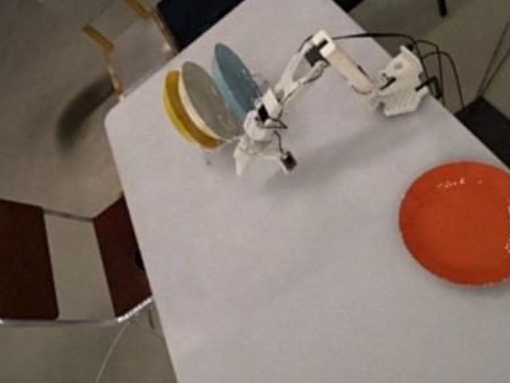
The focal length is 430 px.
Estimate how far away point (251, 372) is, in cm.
76.9
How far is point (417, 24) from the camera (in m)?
1.740
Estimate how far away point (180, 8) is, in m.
1.827
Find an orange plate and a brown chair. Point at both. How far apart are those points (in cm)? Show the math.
Orange plate: pixel (467, 218), depth ≈ 70.1 cm
Brown chair: pixel (34, 304), depth ≈ 113.8 cm
Gap across the image ≈ 96.5 cm
Depth gap = 113.8 − 70.1 = 43.7 cm
Distance = √(gap across the image² + depth gap²) = √(96.5² + 43.7²) = 105.9 cm
